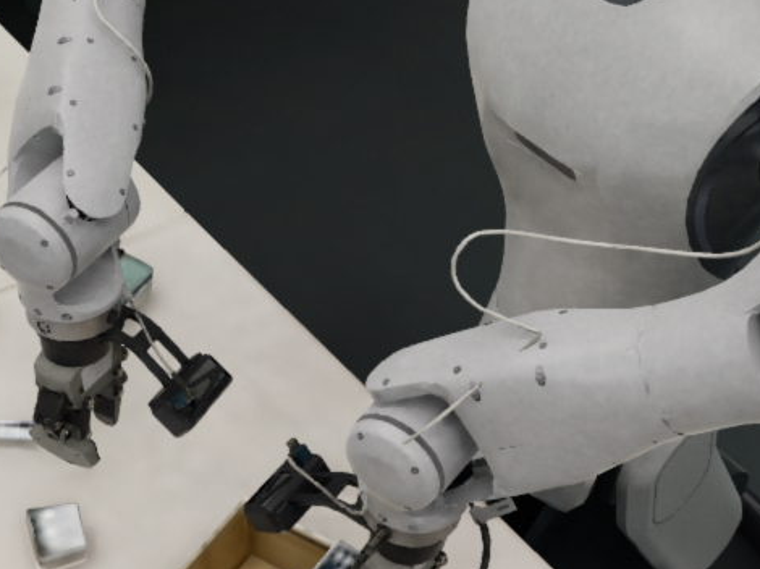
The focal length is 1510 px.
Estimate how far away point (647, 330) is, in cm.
89.4
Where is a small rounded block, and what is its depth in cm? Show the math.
Pixel: (60, 547)
Endpoints: (50, 506), (63, 568)
Size in pixels = √((63 - 50)² + (568 - 506)²) = 63 px
True size ≈ 5.7 cm
Distance = focal length · true size / size in pixels = 1510 · 5.7 / 63 = 136.6 cm
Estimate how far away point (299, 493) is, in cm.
112.8
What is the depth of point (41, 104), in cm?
114.7
